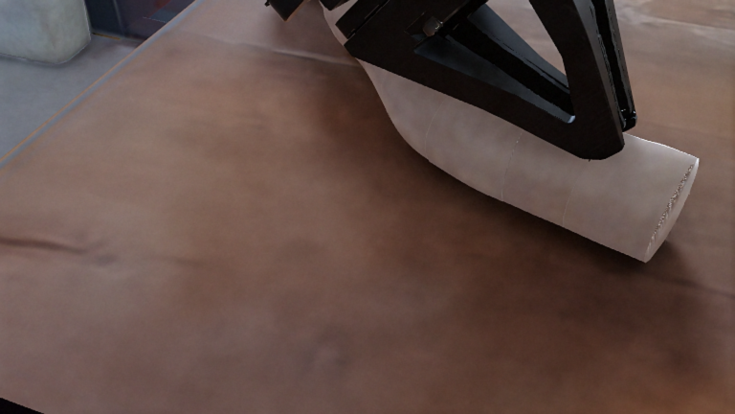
Question: Could you figure out which of point 142,218 and point 204,11 is farther away?
Answer: point 204,11

Question: Tell me if point 599,22 is beyond 0.4 meters from the camera.
Answer: No

Question: Estimate the distance between the camera and point 521,226. Measure in metres. Number only.
Answer: 0.250

Question: Range to point 151,80? Measure in metres. Number only.
Answer: 0.319

Question: Is point 335,10 more distant from the camera than 0.2 meters?
Answer: Yes

Question: What distance separates point 73,377 from the camera? Measure in metres. Number only.
Answer: 0.209

Question: Taking depth into account, what's the distance between point 73,377 and point 142,218? Measure in metres. Number only.
Answer: 0.063

